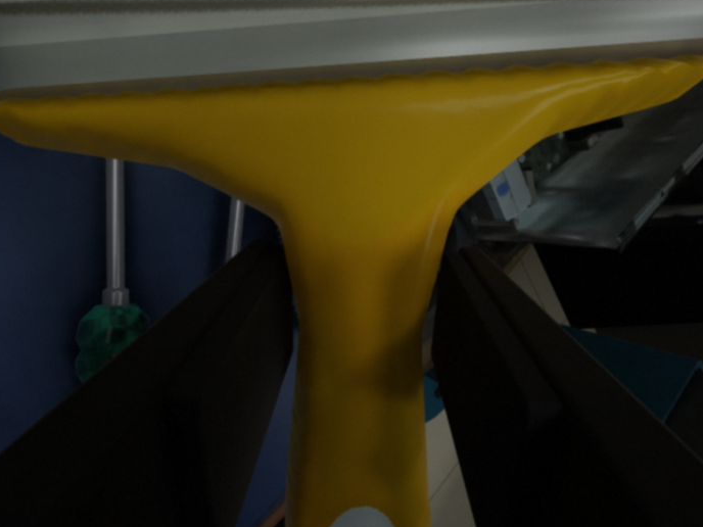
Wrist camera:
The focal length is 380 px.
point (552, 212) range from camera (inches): 9.4
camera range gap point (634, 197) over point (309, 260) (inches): 6.0
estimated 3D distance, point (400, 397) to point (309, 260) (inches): 1.1
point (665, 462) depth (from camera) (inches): 1.0
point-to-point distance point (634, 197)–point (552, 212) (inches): 1.7
